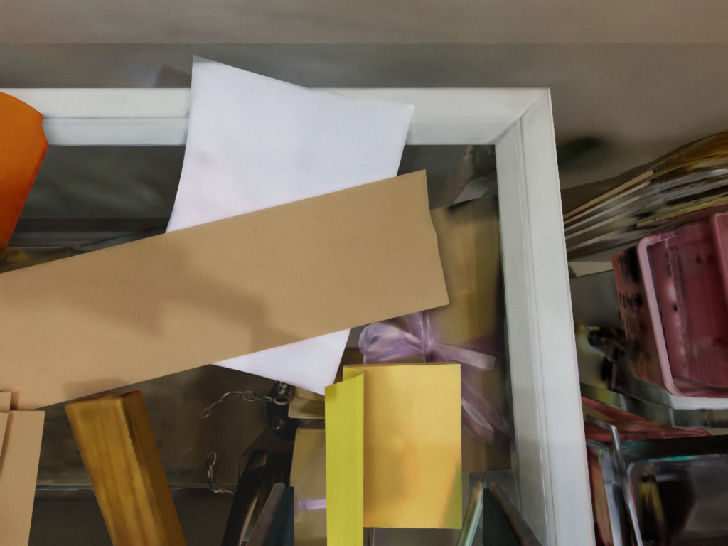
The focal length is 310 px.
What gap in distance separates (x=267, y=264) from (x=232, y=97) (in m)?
0.13

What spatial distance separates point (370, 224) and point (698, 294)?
503 mm

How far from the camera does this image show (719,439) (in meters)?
0.65

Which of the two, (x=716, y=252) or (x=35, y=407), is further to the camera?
(x=716, y=252)

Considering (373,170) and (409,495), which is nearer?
(409,495)

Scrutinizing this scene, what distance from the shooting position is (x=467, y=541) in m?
0.21

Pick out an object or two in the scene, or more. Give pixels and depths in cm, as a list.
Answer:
- long flat tan strip [82,339]: 23.3 cm
- pink crate [639,280]: 45.7 cm
- white paper sheet [259,138]: 24.6 cm
- paint scraper [134,512]: 20.0 cm

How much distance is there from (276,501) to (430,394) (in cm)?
13.7

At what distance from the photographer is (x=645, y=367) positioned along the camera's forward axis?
0.46 meters

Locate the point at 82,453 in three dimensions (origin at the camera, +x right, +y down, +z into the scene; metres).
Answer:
(-0.184, 0.117, 0.205)

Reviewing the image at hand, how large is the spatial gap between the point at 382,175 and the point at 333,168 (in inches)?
1.56

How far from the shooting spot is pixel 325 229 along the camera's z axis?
0.25 metres

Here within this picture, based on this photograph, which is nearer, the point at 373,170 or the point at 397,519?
the point at 397,519

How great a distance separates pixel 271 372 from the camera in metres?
0.23

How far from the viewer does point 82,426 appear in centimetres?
20.7

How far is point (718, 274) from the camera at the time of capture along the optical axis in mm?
413

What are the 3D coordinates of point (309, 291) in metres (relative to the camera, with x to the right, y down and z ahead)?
(-0.041, 0.014, 0.239)

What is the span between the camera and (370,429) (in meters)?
0.21
